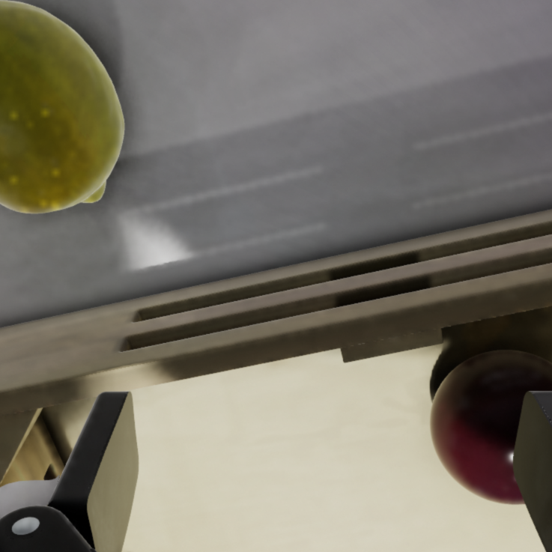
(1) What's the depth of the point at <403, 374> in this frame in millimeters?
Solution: 260 millimeters
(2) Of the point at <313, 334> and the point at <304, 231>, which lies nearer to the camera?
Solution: the point at <313, 334>
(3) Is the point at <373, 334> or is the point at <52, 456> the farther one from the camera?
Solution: the point at <52, 456>
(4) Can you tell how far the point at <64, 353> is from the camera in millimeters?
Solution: 222 millimeters
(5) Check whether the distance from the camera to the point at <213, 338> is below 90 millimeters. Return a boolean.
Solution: false
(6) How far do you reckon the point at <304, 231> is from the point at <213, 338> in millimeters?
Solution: 58 millimeters
